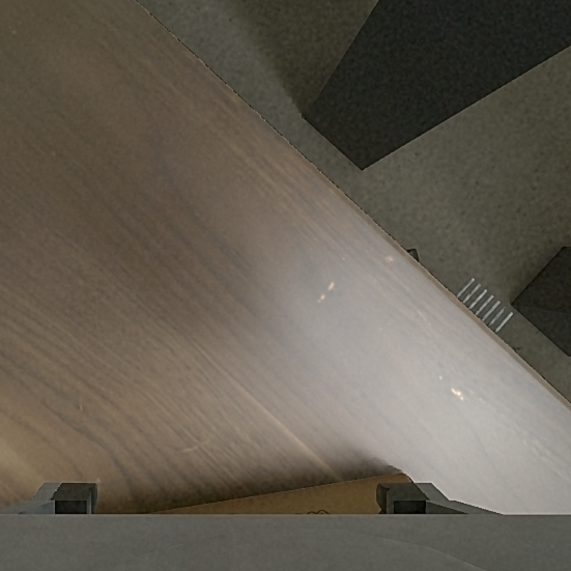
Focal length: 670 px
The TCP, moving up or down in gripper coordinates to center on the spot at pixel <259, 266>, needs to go 6.7 cm up.
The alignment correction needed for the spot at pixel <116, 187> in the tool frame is 5.5 cm left and 10.8 cm up.
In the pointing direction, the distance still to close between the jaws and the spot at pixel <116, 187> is 15.7 cm.
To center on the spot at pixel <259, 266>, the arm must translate right.
